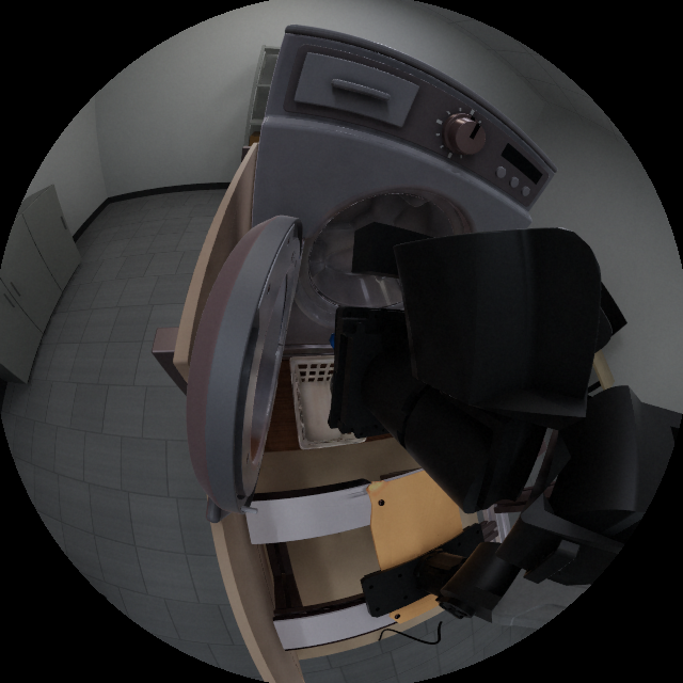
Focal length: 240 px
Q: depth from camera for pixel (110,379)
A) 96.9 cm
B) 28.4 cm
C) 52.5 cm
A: A) 96.9 cm
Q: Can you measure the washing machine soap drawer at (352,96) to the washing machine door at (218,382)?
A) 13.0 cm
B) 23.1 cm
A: B) 23.1 cm
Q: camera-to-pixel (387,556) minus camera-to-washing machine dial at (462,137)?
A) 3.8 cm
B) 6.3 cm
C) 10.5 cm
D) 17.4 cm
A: B) 6.3 cm
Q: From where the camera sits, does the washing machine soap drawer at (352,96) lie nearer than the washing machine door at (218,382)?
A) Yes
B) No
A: B) No
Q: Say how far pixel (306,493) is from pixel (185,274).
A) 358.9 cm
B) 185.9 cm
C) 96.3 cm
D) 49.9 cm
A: B) 185.9 cm
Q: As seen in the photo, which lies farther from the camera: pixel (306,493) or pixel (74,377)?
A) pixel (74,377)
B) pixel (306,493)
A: A) pixel (74,377)
